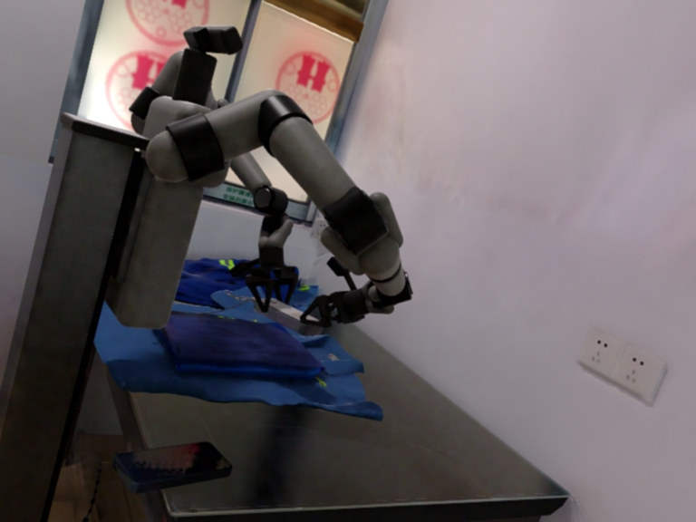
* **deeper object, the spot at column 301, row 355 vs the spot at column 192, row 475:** the spot at column 301, row 355
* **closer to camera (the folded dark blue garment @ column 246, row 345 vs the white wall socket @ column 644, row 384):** the white wall socket
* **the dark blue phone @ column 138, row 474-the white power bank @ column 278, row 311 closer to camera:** the dark blue phone
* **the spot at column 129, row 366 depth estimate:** 1.180 m
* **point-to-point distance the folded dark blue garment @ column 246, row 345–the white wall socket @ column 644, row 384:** 0.867 m
